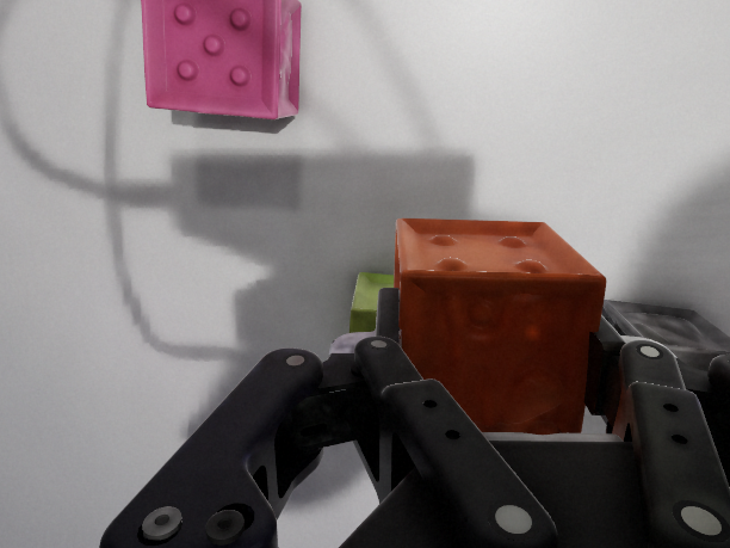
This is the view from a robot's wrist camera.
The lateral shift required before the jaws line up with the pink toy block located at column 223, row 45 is 9.5 cm to the left.
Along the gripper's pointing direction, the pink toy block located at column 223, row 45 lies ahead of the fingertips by 7.0 cm.
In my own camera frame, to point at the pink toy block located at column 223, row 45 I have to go up.
